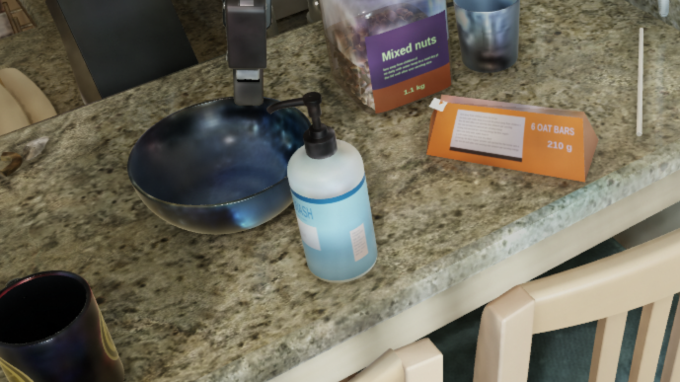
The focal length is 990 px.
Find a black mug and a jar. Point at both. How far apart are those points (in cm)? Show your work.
Black mug: at (57, 307), depth ≈ 82.8 cm
Jar: at (396, 49), depth ≈ 107.4 cm
Gap in the image plane ≈ 36.5 cm
Depth gap = 107.4 - 82.8 = 24.6 cm
Total distance = √(gap in the image plane² + depth gap²) = √(36.5² + 24.6²) = 44.0 cm
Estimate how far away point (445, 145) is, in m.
1.050
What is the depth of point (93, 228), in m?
0.999
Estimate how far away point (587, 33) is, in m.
1.232
